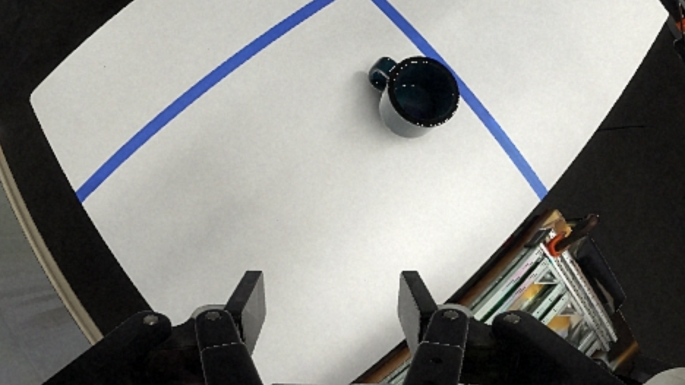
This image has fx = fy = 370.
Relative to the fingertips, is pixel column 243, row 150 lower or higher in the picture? Higher.
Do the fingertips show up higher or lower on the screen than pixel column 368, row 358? Higher.
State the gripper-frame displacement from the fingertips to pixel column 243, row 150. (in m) 0.133 m left / 0.024 m up / 0.413 m forward.
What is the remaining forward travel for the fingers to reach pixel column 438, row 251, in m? Approximately 0.384 m.
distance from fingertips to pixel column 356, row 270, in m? Approximately 0.402 m.
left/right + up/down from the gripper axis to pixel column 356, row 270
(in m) 0.038 m right / 0.151 m down.
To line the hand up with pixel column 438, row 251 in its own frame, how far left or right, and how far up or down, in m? 0.166 m right / 0.129 m down.
